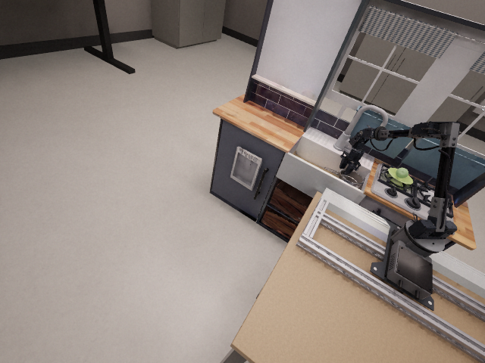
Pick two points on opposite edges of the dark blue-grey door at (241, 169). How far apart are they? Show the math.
Physical span ~ 31.8 cm
Edges: (216, 159), (272, 182)
Span in pixels = sqrt((272 - 216)**2 + (182 - 159)**2) = 61 px
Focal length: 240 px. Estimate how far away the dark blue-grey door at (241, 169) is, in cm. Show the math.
Depth = focal length * physical span / span in pixels = 240 * 31.8 / 61 = 125.1 cm
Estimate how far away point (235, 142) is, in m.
1.106
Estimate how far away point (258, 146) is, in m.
1.048
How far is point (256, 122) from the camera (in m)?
1.068
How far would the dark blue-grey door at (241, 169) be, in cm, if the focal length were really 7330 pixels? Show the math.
Depth = focal length * physical span / span in pixels = 7330 * 31.8 / 61 = 3821.2 cm
